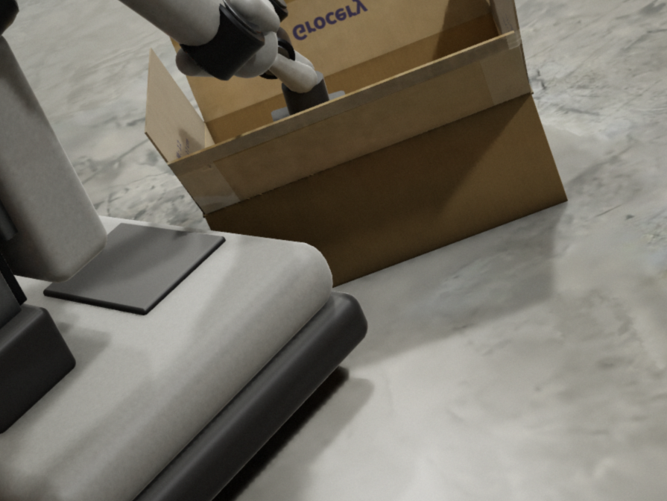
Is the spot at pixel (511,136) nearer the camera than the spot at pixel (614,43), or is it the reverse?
the spot at pixel (511,136)
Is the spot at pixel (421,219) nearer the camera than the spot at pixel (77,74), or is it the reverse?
the spot at pixel (421,219)
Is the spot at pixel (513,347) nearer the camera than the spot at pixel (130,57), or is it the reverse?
the spot at pixel (513,347)
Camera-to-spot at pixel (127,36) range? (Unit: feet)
10.6 ft
